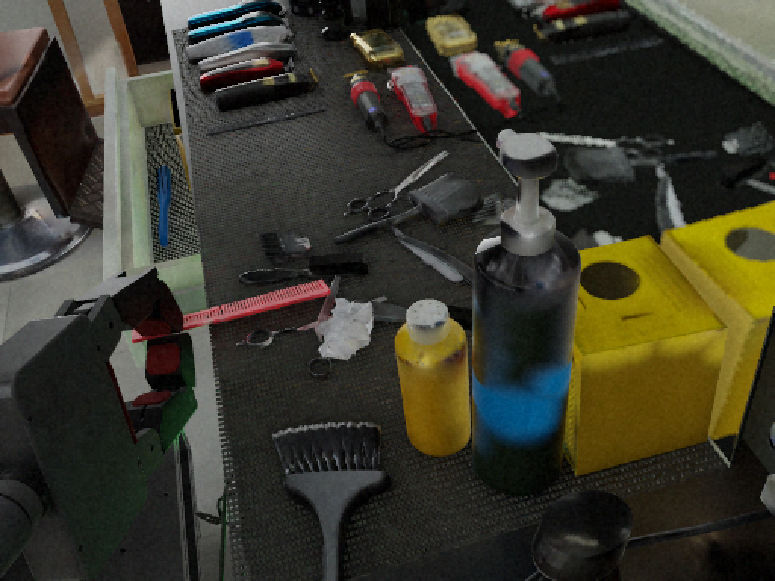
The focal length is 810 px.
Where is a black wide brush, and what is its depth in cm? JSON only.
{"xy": [314, 487], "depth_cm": 66.3}
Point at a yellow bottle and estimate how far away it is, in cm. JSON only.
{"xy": [427, 397], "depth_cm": 64.3}
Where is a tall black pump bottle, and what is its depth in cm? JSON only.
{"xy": [542, 330], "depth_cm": 53.6}
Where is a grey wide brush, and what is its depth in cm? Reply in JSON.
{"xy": [438, 194], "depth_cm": 95.8}
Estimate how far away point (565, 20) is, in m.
0.77
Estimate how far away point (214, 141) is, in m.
1.17
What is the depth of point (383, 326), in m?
0.83
